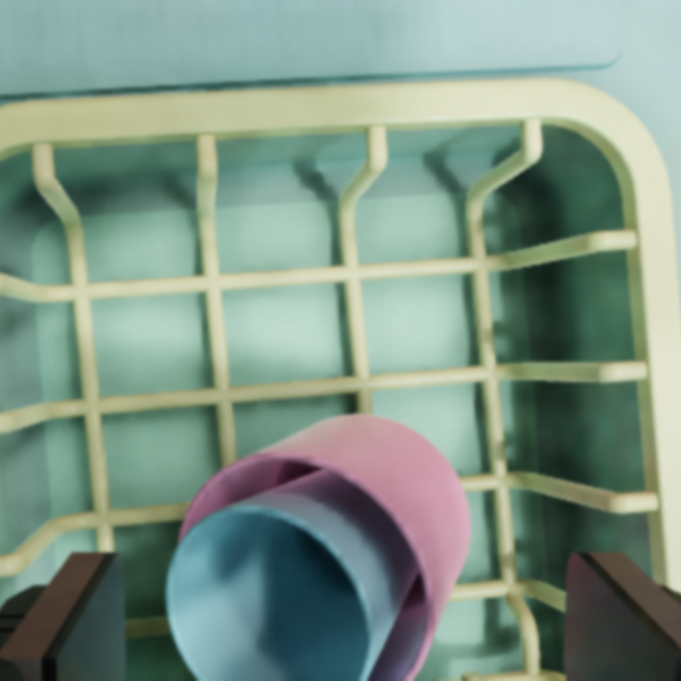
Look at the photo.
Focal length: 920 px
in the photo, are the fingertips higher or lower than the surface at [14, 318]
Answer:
Lower.
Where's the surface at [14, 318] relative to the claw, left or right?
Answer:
left
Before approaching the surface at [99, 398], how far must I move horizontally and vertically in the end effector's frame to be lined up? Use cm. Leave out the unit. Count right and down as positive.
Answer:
[-5.0, -2.1]
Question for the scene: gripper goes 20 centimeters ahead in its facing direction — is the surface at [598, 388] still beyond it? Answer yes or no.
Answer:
No.
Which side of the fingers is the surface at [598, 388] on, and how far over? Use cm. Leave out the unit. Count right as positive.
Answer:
+6.0
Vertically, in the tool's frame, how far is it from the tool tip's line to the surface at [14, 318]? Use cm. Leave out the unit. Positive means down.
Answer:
-3.8
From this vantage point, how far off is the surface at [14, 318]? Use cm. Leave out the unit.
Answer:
20.3
